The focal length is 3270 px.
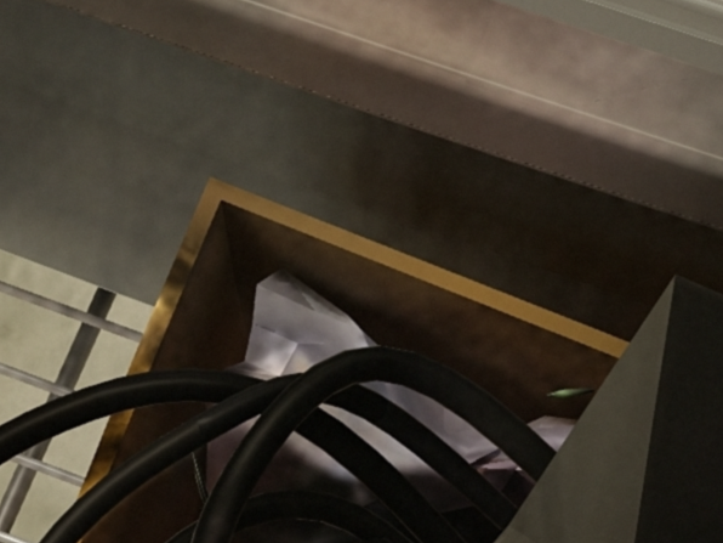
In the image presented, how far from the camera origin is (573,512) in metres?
0.523

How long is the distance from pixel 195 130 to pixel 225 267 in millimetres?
38

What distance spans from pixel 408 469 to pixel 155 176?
12.8 cm

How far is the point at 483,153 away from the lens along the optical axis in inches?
24.01

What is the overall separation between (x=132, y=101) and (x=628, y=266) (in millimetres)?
105

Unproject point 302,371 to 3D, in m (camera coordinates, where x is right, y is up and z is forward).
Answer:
(-0.011, -0.019, 0.609)

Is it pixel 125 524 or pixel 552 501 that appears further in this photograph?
pixel 125 524

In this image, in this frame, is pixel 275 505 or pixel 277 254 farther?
pixel 277 254

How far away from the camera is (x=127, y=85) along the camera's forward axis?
0.646 metres

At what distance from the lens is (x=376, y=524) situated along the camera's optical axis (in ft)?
1.861

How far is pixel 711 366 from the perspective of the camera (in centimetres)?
49.5

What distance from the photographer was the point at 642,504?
1.573 feet

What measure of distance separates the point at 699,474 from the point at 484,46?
0.311 feet

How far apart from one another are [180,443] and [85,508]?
19 mm

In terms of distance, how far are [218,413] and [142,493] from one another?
7.6 cm

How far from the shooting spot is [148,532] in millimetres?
647

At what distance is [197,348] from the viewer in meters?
0.633

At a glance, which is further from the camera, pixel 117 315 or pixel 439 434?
pixel 117 315

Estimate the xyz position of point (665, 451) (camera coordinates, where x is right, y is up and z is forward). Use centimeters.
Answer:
(4.5, -2.7, 48.5)

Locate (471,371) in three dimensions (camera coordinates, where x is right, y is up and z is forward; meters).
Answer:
(0.021, -0.019, 0.636)

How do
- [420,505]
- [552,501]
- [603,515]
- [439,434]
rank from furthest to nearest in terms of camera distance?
[439,434]
[420,505]
[552,501]
[603,515]

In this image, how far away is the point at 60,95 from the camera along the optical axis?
667 millimetres

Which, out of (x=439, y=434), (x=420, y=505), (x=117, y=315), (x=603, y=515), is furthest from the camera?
(x=117, y=315)
